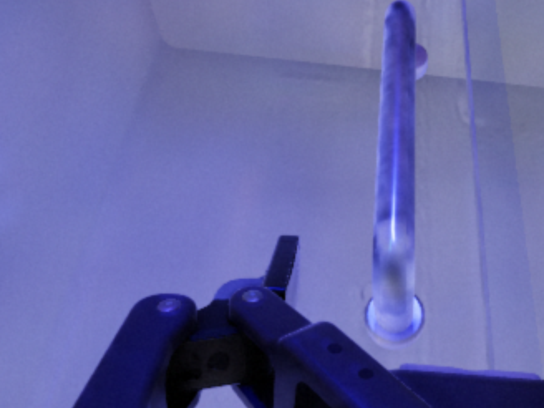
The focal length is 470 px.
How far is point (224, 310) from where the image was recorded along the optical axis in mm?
119

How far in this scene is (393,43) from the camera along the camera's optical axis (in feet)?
0.929

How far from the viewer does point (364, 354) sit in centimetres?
8.7

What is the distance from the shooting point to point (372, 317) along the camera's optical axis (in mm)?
251

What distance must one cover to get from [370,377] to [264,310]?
0.034 m

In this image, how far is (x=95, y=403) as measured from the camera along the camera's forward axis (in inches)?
3.28

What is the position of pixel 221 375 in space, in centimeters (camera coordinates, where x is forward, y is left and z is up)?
(11.4, 1.1, -4.1)

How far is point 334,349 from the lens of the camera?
0.089 m

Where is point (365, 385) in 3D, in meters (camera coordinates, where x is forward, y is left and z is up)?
(0.079, -0.017, -0.031)

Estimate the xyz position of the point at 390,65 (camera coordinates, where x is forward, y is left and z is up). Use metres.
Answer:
(0.275, -0.072, 0.082)

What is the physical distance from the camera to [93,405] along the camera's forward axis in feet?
0.272

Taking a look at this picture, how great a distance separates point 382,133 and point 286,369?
0.606 feet

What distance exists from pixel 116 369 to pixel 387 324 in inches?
6.67

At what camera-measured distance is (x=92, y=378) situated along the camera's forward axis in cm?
8.9

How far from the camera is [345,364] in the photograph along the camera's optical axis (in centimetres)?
8.5

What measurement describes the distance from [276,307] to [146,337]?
0.091 ft
